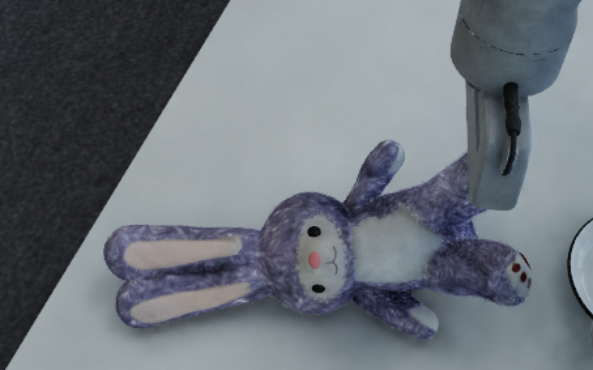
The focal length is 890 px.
Tell me which of the surface at column 263, row 369 and the surface at column 558, row 83 sits nearer to the lens.
The surface at column 263, row 369

Depth ordering question: the surface at column 119, row 73 in front of the surface at column 106, row 275 relative to the camera? True or false?
False

How far away does the purple bunny doll at column 293, row 266 sit from the point where this was shot? A rough figure will do.
0.86 m

Please tell me the depth of the surface at column 24, row 318 as seen from the camera. A rough figure will do.
1.80 m

Which has the larger depth value, the surface at column 340, row 132 or the surface at column 174, row 241?
The surface at column 340, row 132

How far off is the surface at column 106, row 275 from the purple bunny doll at column 293, row 266? A rough figure will do.
0.22 m

